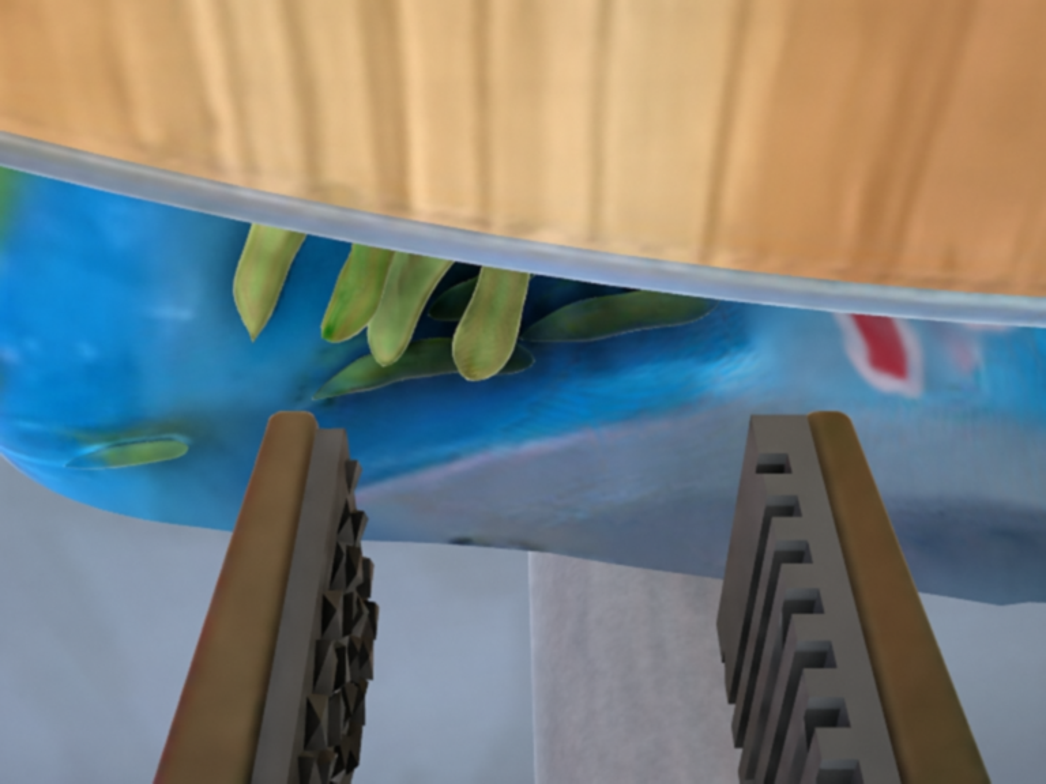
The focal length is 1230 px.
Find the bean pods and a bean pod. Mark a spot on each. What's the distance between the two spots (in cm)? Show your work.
Bean pods: at (632, 309), depth: about 28.2 cm
Bean pod: at (354, 293), depth: about 25.4 cm
Offset across the image: about 6.0 cm
Depth offset = 28.2 - 25.4 = 2.8 cm
Distance = sqrt(offset across the image^2 + depth offset^2) = sqrt(6.0^2 + 2.8^2) = 6.6 cm
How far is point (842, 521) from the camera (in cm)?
8.1
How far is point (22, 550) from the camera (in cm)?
128.4
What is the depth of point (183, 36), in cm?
13.4
